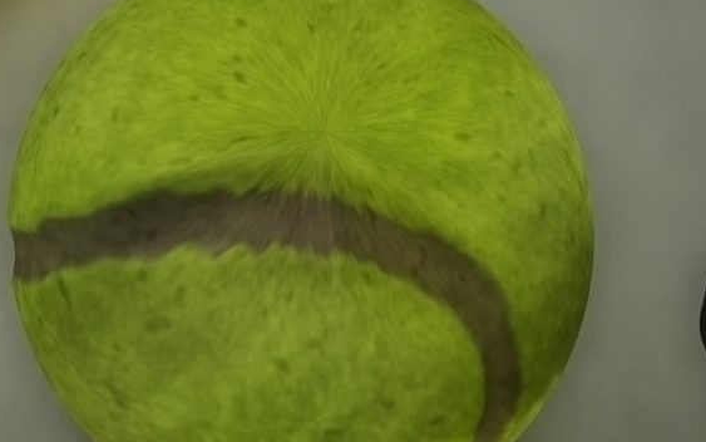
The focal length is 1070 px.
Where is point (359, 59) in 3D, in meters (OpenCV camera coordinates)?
(0.001, -0.014, 0.093)

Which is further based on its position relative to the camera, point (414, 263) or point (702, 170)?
point (702, 170)

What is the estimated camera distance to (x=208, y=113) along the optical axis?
0.296 feet

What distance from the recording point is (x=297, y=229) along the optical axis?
0.291 ft

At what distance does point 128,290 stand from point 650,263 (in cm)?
9.0

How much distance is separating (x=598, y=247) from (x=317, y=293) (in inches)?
3.10

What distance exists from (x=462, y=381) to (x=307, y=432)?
1.4 cm

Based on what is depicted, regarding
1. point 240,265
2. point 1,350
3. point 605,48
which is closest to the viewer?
point 240,265

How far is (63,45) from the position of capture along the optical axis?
6.14 inches

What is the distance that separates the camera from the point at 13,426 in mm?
141

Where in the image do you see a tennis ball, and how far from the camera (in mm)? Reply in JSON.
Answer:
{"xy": [391, 236], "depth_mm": 90}

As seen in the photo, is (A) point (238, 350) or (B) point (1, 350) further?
(B) point (1, 350)

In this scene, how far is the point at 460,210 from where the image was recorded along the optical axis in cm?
9.2

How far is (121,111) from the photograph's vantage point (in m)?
0.094

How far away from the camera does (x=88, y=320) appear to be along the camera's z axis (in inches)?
3.72

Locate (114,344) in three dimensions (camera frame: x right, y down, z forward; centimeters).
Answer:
(-2.1, 1.1, 9.4)

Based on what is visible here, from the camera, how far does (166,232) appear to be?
3.56 inches
